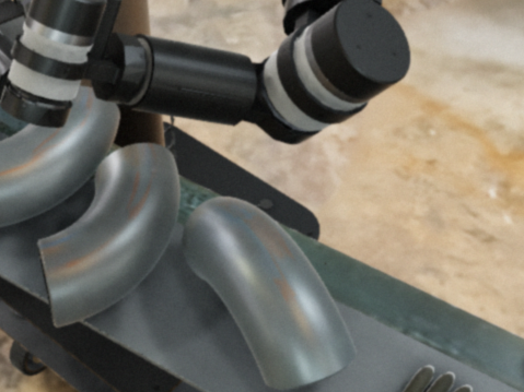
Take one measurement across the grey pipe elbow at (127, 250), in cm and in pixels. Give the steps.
Physical size ≈ 10.8 cm
Endpoints: (83, 215), (151, 269)
Size in the image = √((151 − 83)² + (269 − 215)²) = 87 px
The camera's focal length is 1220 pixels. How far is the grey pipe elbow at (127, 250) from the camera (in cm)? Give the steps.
Distance from the camera = focal length × physical size / size in the image = 1220 × 10.8 / 87 = 151.4 cm
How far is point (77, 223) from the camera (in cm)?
152.4
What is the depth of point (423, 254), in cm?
303.6
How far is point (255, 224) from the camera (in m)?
1.455
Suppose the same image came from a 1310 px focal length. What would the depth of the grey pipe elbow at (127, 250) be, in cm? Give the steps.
Distance from the camera = focal length × physical size / size in the image = 1310 × 10.8 / 87 = 162.6 cm
